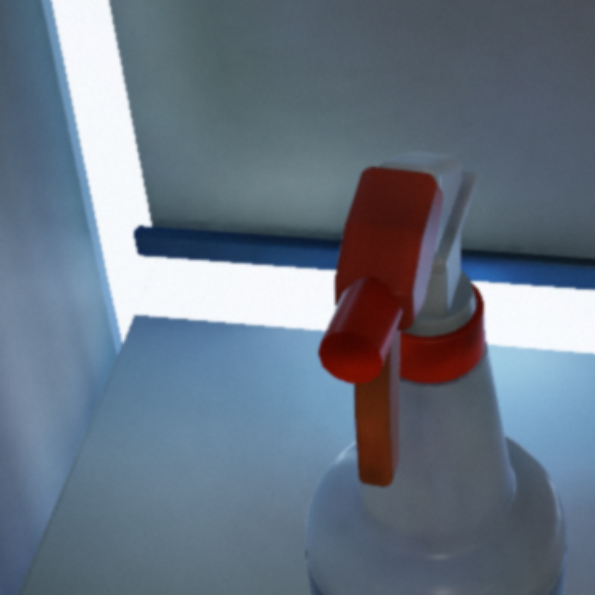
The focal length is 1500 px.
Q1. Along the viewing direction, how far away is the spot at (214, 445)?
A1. about 720 millimetres

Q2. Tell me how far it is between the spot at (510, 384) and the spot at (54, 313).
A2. about 223 millimetres

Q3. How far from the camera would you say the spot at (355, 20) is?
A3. about 649 millimetres

